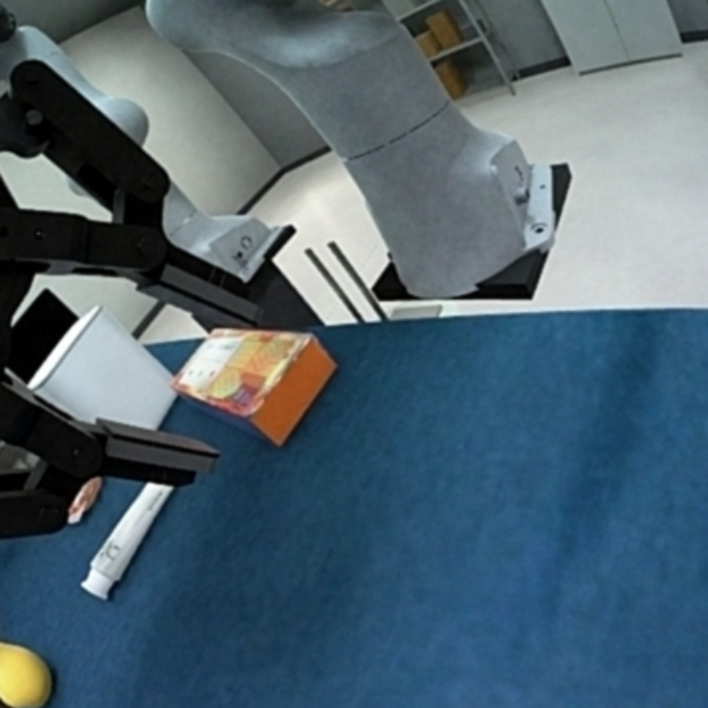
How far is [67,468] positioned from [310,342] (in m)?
0.297

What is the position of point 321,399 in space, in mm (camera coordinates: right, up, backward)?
(-29, -41, -387)

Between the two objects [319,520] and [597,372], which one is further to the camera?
[319,520]

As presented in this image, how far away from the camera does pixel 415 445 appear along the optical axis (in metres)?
0.294

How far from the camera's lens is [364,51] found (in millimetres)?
249

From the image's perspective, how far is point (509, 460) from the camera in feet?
0.808

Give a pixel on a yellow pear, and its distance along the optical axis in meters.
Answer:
[29,688], 0.247 meters

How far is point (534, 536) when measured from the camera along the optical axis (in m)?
0.204

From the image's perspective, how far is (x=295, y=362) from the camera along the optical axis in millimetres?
375

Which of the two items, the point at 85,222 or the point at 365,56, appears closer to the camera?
the point at 85,222

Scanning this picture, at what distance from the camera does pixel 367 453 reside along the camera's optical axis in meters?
0.313

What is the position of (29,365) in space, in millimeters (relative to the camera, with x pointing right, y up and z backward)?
(-1397, -31, -1502)

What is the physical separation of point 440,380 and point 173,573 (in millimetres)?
284

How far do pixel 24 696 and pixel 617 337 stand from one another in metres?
0.612

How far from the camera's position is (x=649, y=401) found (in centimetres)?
21.6

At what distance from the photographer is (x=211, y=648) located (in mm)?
249

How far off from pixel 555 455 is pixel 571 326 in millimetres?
104

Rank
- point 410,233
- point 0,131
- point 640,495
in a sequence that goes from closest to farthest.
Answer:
point 0,131
point 640,495
point 410,233
